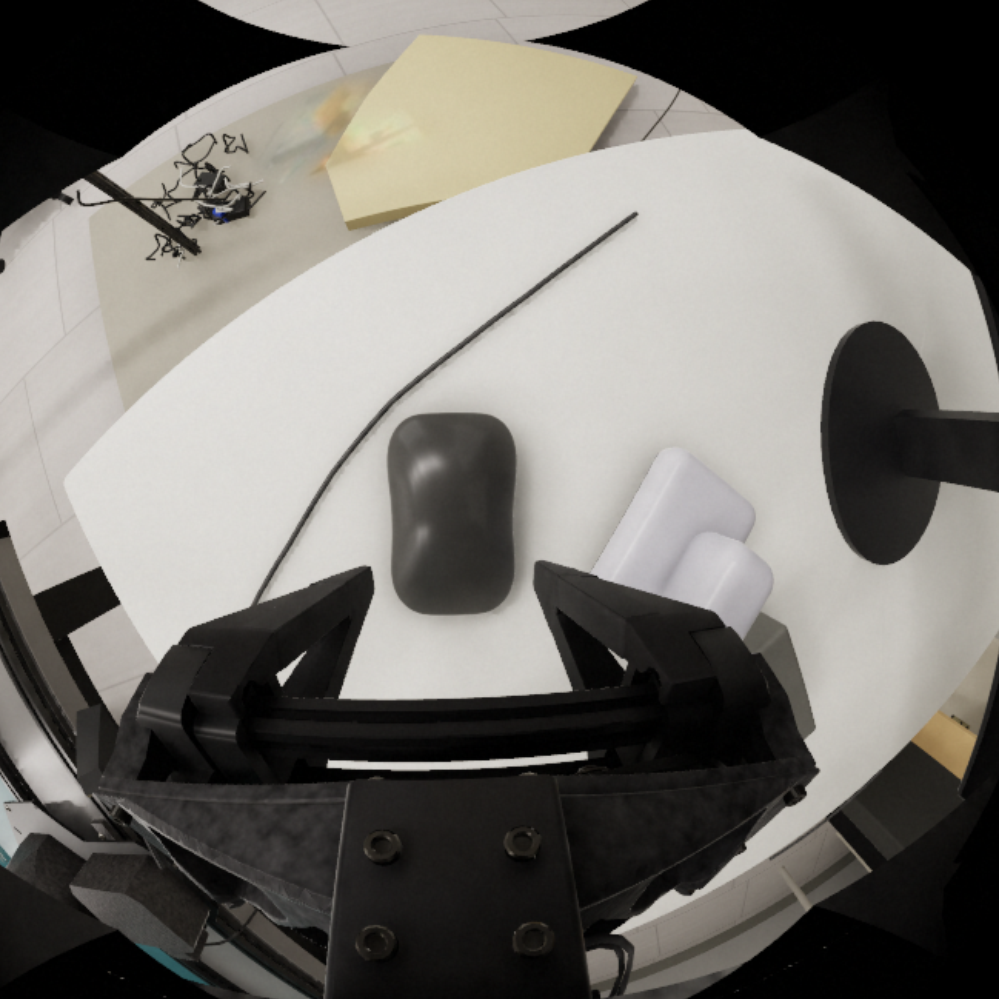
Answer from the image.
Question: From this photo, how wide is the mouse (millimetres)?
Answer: 58

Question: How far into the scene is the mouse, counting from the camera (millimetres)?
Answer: 194

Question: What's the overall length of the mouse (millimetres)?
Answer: 102

